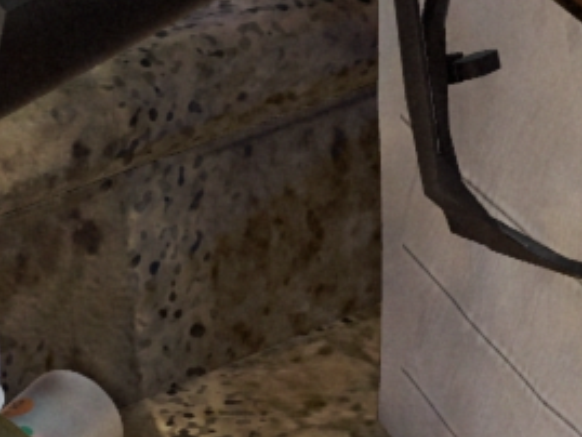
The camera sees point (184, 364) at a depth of 40 inches.
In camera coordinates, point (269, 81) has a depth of 39 inches.
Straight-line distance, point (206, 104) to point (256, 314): 4 inches.
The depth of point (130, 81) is 38 inches.
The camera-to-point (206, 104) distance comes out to 38 inches.
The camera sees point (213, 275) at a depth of 40 inches.
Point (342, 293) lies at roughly 42 inches from the camera.
